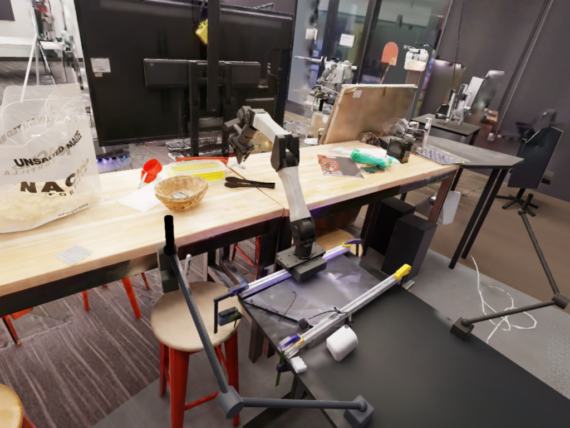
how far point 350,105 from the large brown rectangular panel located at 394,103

46 cm

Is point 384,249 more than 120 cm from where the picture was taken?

yes

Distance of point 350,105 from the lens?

212 cm

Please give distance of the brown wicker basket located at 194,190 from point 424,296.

192 cm

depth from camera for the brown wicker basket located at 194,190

134 cm

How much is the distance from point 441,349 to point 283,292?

55 cm

